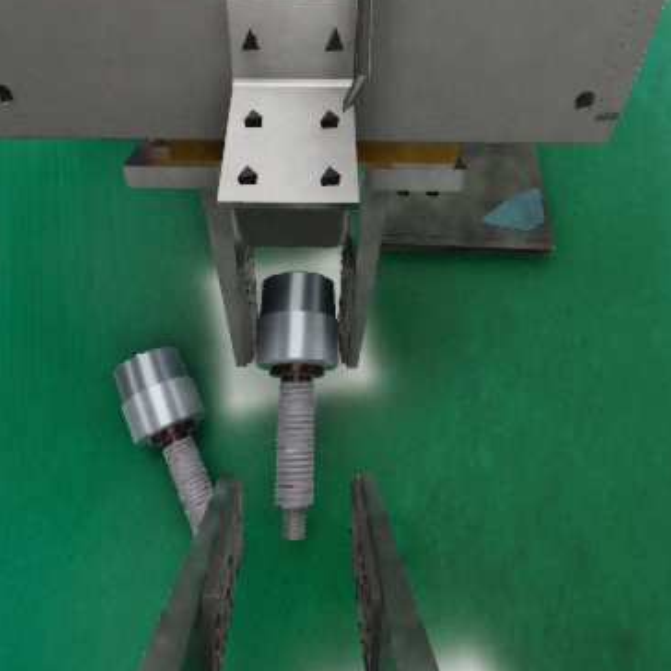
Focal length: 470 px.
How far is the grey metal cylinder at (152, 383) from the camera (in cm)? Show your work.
Real size ≈ 4.0 cm
Opposite edges: (140, 353), (175, 440)
Size in pixels = √((175 - 140)² + (440 - 353)²) = 94 px
Distance = focal length · real size / size in pixels = 470 · 4.0 / 94 = 20.0 cm
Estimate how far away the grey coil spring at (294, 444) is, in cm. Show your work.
Real size ≈ 4.2 cm
Opposite edges: (293, 506), (296, 381)
Size in pixels = √((296 - 293)² + (506 - 381)²) = 125 px
Distance = focal length · real size / size in pixels = 470 · 4.2 / 125 = 15.8 cm
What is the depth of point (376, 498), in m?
0.128
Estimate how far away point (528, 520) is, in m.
0.209
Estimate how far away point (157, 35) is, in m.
0.102
